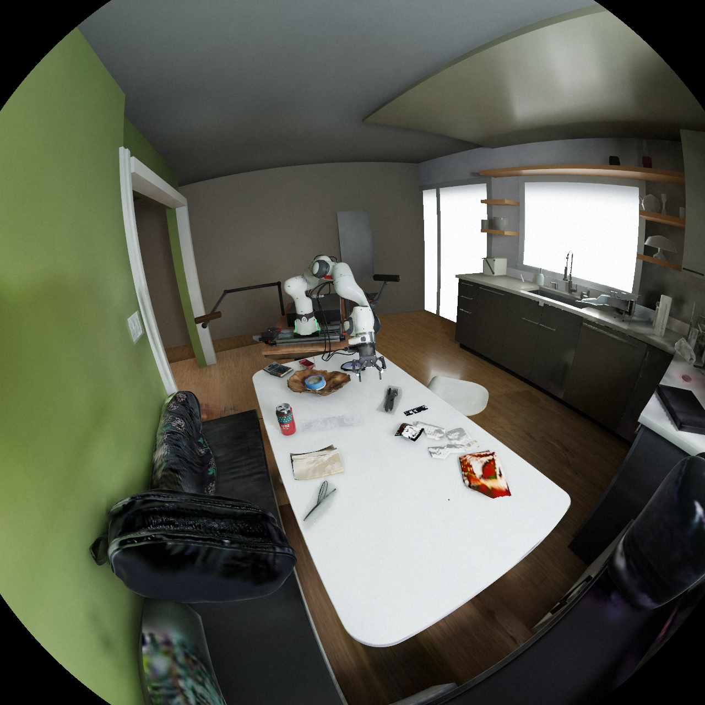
Ranking the black backpack located at (168, 535) and the crumpled snack packet located at (491, 482) by distance from the camera, which comes out farther?
The more distant is the crumpled snack packet.
Where along the depth axis is the small clear bag located at (312, 514), counting from the camera?
Its depth is about 764 millimetres.
dist the black backpack located at (168, 535) to the small clear bag located at (312, 514)?
Somewhere around 410 millimetres.
